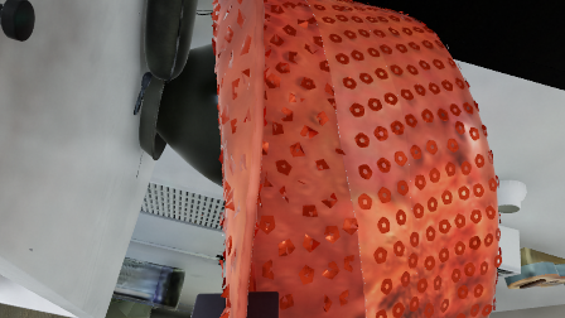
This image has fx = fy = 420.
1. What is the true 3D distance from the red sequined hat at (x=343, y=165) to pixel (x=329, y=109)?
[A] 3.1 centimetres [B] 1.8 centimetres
[B]
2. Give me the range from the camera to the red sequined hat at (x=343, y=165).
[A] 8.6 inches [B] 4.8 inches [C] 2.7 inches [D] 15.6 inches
[B]
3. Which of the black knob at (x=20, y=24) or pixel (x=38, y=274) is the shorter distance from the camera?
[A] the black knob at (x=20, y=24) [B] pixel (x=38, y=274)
[A]
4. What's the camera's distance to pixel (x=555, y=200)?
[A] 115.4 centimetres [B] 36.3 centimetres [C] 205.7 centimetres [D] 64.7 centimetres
[A]
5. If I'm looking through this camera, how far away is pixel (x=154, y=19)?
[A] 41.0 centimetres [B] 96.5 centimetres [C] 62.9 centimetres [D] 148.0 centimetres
[A]
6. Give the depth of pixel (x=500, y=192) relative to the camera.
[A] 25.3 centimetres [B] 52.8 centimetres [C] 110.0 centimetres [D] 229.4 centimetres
[C]
